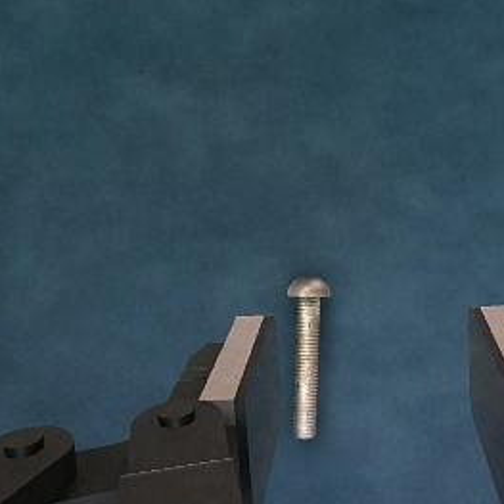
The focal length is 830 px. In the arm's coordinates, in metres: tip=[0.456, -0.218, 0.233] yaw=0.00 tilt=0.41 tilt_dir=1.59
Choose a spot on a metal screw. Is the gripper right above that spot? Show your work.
Metal screw: pixel (309, 332)
Spot straight below the gripper: (377, 367)
Error right in the picture ≈ -0.023 m
Error up in the picture ≈ 0.013 m
Picture right, in the arm's axes = (cos(yaw), sin(yaw)) = (cos(0.00), sin(0.00)) = (1.000, 0.000)
Picture up, in the arm's axes = (-sin(yaw), cos(yaw)) = (0.000, 1.000)
Move = error right × picture right + error up × picture up = -0.023 × (1.000, 0.000) + 0.013 × (0.000, 1.000) = (-0.023, 0.013) m
Goal = tip + move = (0.456, -0.218) + (-0.023, 0.013) = (0.433, -0.205) m
Distance to move = √((-0.023)² + 0.013²) = 0.026 m
Lined up (within 0.02 m)? 0.026 ≥ 0.02, so no
